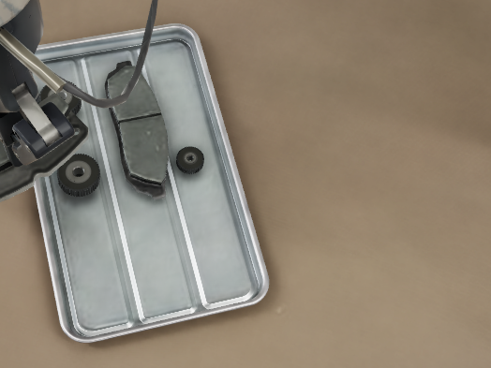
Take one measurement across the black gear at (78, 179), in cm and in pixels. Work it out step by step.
Physical span ≈ 3.2 cm
Opposite edges: (78, 153), (78, 196)
Span in the image = 196 - 153 = 43 px
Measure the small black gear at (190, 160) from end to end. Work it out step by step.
Physical span ≈ 2.2 cm
Opposite edges: (190, 146), (190, 174)
Span in the image = 174 - 146 = 28 px
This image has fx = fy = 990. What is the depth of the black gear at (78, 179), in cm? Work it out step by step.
Depth = focal length * physical span / span in the image = 990 * 3.2 / 43 = 73.7 cm
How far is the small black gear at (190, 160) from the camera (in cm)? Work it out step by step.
Depth = focal length * physical span / span in the image = 990 * 2.2 / 28 = 77.8 cm
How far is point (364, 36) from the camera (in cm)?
82.0
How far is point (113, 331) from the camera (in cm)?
66.0
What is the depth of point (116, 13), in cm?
80.3
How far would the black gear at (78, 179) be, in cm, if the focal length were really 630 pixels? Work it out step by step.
Depth = focal length * physical span / span in the image = 630 * 3.2 / 43 = 46.9 cm
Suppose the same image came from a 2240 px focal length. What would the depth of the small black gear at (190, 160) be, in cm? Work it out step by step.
Depth = focal length * physical span / span in the image = 2240 * 2.2 / 28 = 176.0 cm
